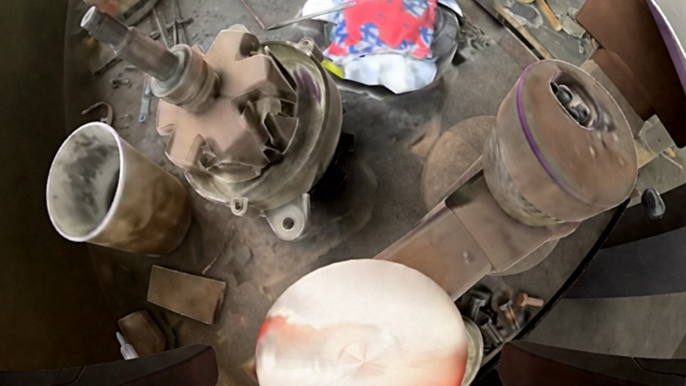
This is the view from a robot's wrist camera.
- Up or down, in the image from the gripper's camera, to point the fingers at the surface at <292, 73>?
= up
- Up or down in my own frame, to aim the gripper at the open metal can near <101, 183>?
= Up
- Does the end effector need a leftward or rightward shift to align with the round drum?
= right
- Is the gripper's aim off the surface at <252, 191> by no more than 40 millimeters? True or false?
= False
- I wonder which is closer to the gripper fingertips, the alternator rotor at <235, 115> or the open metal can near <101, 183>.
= alternator rotor
